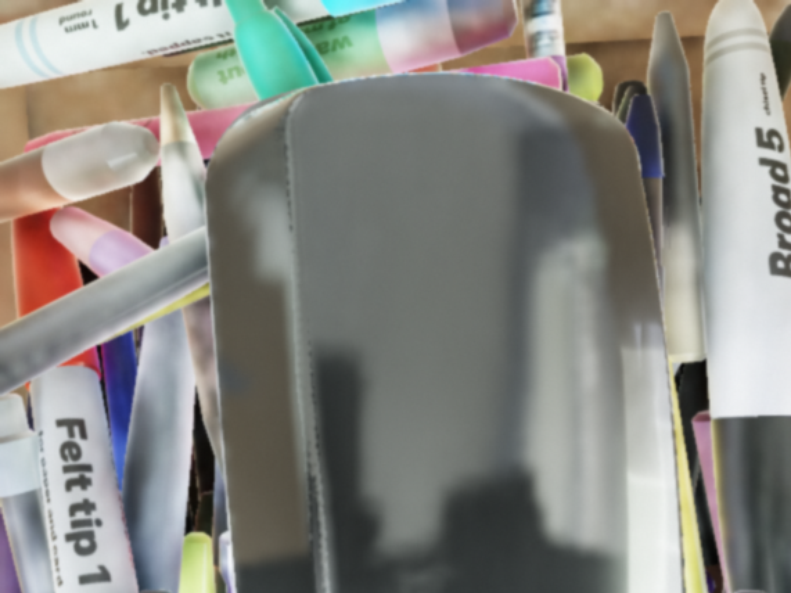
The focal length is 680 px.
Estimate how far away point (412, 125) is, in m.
0.084
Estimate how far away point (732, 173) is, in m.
0.128
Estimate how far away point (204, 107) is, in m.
0.134
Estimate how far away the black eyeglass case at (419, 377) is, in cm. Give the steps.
Real size ≈ 6.3 cm
Edge pixels: (217, 392), (668, 360)
Size in the image = √((668 - 217)² + (392 - 360)²) = 452 px
Distance = focal length · real size / size in the image = 680 · 6.3 / 452 = 9.5 cm
